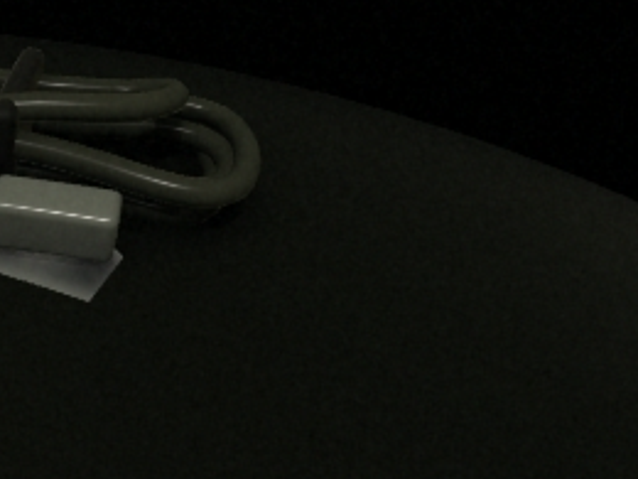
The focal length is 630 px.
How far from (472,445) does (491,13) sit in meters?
0.143

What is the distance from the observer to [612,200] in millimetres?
251

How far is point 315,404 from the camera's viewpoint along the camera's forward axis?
0.371ft

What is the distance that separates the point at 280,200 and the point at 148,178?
43 millimetres

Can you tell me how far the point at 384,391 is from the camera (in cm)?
12.2

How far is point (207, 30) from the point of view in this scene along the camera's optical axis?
0.628ft

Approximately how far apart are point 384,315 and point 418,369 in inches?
0.59

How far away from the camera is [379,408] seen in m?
0.118

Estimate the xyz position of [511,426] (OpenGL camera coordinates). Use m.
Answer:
(0.043, -0.039, -0.129)

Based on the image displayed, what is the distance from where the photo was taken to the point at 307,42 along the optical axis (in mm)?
199

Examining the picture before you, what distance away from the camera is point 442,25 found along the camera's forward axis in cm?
20.1

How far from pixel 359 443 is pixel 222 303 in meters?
0.039

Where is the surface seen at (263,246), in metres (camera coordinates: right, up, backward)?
(-0.012, -0.002, -0.141)

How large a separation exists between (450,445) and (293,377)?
0.035 metres

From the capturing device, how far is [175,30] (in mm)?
189

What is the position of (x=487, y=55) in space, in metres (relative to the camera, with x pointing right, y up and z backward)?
(0.059, 0.065, -0.210)

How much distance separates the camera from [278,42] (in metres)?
0.198

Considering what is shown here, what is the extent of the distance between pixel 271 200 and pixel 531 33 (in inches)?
4.65
